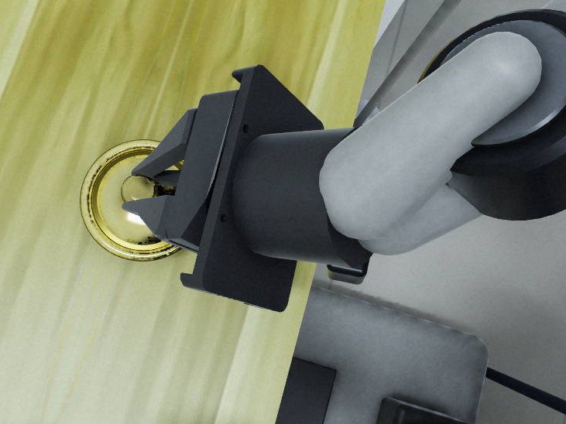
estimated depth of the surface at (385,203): 166 mm.
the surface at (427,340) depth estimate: 896 mm.
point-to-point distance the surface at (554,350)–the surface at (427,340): 446 mm.
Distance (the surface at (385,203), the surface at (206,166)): 84 mm.
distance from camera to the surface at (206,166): 211 mm.
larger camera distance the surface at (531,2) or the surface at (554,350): The surface at (531,2).
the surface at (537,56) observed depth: 143 mm.
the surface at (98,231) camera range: 288 mm.
